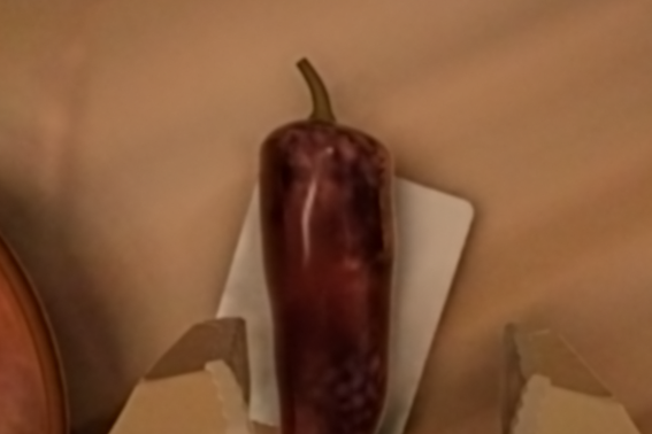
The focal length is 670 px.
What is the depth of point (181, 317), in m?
0.243
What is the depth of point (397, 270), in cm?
23.3
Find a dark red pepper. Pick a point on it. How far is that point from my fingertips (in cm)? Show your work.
Where the fingertips would meet: pixel (367, 350), depth ≈ 18.2 cm
Dark red pepper: pixel (316, 183), depth ≈ 19.3 cm
Forward = object depth - fingertip depth = 19.3 - 18.2 = 1.1 cm
Right of the fingertips ≈ -1.5 cm
Down from the fingertips ≈ -4.7 cm
Total distance = √(forward² + right² + down²) = √(1.1² + (-1.5)² + (-4.7)²) = 5.1 cm
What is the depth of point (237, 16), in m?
0.244
